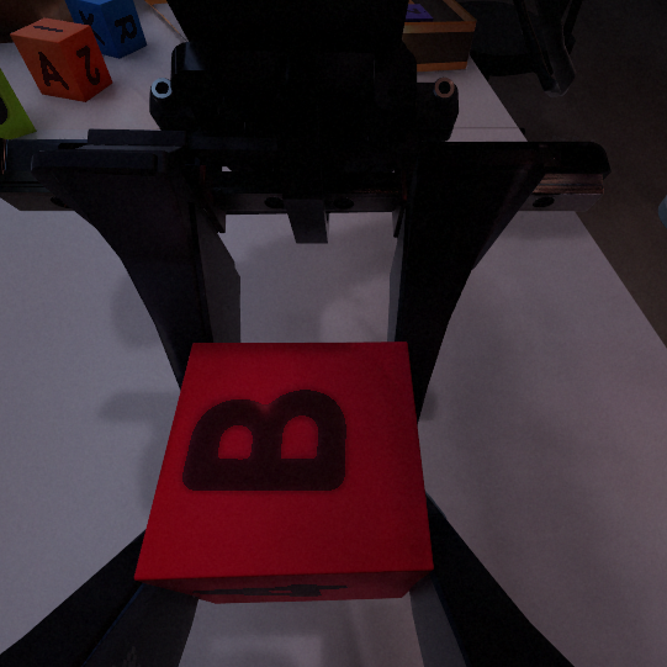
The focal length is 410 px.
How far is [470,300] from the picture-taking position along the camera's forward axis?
0.289 metres

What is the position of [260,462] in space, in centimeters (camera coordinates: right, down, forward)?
(-1.4, 2.6, 8.0)

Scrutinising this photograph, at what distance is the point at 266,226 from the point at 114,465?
0.206 metres

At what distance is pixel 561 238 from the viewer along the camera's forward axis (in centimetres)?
33.3

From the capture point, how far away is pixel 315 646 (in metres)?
0.161

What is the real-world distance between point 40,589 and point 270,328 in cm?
17.1

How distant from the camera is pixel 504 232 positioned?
33.8 centimetres

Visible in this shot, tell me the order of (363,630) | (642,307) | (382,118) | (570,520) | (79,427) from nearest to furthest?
(382,118), (363,630), (570,520), (79,427), (642,307)

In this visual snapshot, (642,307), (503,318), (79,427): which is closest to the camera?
(79,427)

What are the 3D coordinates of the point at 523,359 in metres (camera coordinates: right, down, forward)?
(0.123, 0.018, 0.255)

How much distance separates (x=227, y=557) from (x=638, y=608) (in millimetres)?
203

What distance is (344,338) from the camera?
10.54 inches

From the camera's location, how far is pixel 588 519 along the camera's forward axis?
190mm

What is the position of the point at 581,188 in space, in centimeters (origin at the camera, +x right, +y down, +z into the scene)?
(7.2, -4.1, 11.8)

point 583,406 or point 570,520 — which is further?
point 583,406

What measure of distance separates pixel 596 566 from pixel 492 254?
0.224m

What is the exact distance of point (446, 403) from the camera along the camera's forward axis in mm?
235

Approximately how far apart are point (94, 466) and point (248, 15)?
0.683ft

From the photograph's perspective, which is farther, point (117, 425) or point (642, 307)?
point (642, 307)

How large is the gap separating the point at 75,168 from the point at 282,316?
18.8 centimetres

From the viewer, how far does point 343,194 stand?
0.393ft

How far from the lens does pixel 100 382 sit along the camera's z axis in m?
0.248

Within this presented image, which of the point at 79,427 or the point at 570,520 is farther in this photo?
the point at 79,427
